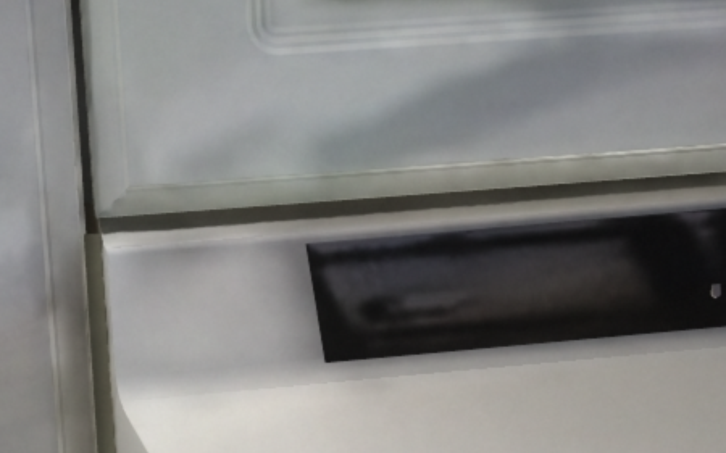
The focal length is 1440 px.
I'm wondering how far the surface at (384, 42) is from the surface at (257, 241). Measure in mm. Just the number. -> 87
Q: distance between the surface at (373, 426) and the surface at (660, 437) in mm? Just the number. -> 105
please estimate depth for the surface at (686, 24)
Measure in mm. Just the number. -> 562
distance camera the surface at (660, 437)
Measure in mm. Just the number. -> 549
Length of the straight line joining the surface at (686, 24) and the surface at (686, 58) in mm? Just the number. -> 13
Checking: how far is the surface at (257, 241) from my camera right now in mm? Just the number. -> 538
